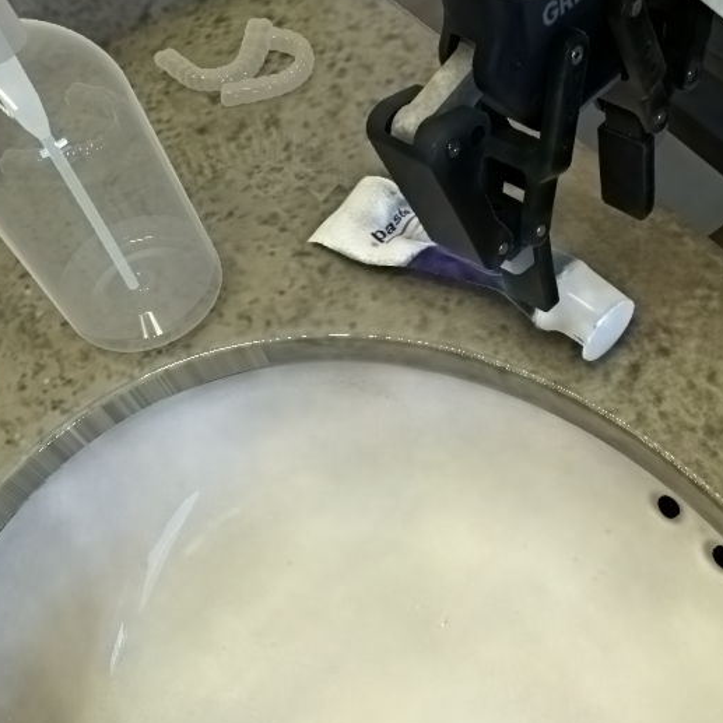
From the camera's point of view, is the clear retainer @ 176,65 or the clear soap pump bottle @ 118,263 farther away?
The clear retainer.
From the camera's point of view, is the spot at 565,136 or the dental retainer @ 269,88 farther away?
The dental retainer @ 269,88.
From the camera's point of view, is the spot at 526,473 or the spot at 323,51 farther away?
The spot at 323,51.
From the camera's point of view, is the spot at 607,355 or the spot at 513,508 farther away?
The spot at 513,508.
Distance between the clear soap pump bottle @ 118,263 and the clear retainer @ 176,65 please
In centimeters, please.
19.8cm.
